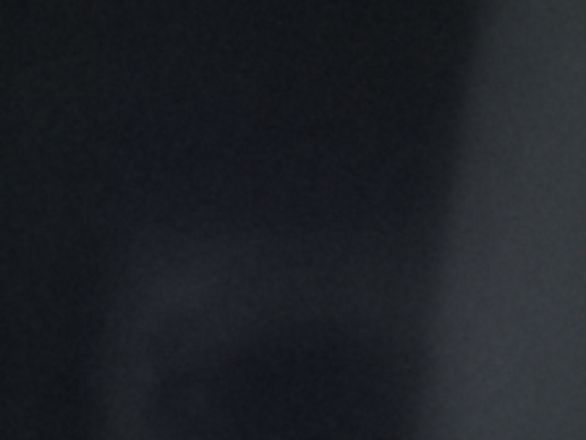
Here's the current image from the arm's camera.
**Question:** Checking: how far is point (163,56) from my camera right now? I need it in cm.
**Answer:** 7.4

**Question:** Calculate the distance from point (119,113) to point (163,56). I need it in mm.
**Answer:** 3

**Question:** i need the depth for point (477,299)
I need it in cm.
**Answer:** 7.3

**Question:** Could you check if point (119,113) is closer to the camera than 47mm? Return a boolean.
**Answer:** false

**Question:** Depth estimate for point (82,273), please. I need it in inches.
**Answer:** 2.9

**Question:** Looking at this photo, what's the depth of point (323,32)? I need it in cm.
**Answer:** 7.4

